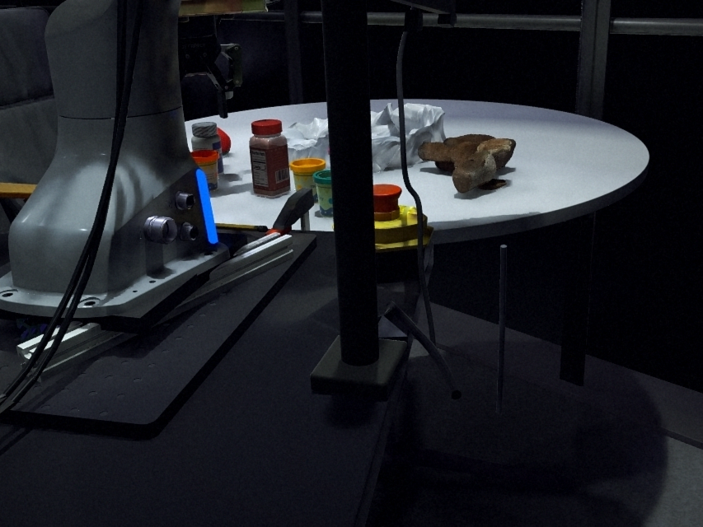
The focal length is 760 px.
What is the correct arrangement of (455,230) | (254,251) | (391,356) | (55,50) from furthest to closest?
(455,230) → (254,251) → (55,50) → (391,356)

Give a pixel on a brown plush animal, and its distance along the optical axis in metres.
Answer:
(480, 151), 1.089 metres

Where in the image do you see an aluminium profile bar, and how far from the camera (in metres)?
(255, 263), 0.772 metres

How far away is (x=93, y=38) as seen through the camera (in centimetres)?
63.2

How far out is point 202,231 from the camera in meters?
0.73

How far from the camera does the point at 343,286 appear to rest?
0.56 meters

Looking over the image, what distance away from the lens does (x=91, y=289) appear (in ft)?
2.05

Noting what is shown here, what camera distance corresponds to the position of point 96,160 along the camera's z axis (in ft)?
2.15

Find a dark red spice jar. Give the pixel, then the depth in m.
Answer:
(267, 162), 1.095 m

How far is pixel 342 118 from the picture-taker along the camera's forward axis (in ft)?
1.69

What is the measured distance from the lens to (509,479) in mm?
1606

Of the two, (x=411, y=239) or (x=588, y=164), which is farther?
(x=588, y=164)

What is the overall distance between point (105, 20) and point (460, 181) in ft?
1.85

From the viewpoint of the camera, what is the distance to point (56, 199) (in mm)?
640

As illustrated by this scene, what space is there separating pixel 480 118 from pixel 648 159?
44.4cm

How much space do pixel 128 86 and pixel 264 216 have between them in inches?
17.79

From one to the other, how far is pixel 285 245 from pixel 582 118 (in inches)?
38.75

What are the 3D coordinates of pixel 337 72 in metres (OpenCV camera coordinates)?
(-0.009, -0.126, 0.504)

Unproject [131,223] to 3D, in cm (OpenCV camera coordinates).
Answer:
(-18.4, -3.3, 64.1)

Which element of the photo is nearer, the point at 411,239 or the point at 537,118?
the point at 411,239
